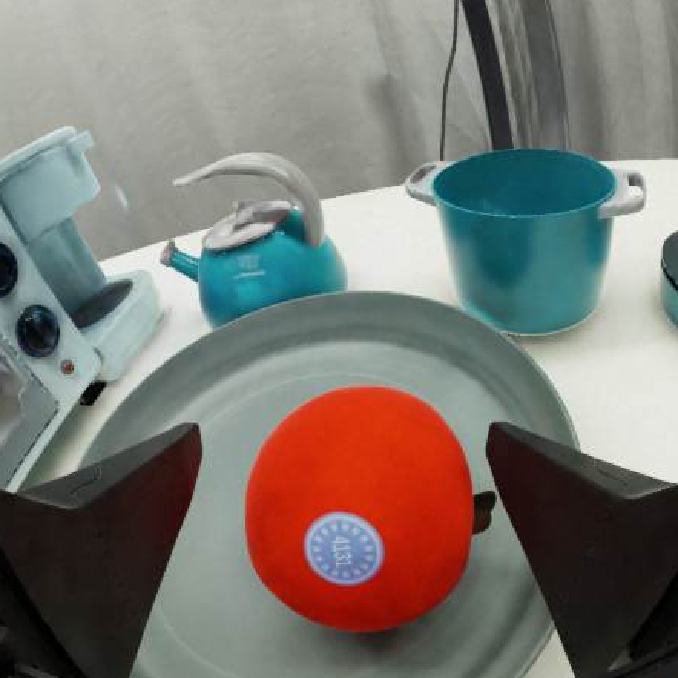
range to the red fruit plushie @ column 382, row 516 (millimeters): 94
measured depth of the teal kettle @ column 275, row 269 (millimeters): 265
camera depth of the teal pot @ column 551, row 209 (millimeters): 262
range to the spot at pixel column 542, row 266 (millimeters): 189
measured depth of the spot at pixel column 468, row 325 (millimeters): 202
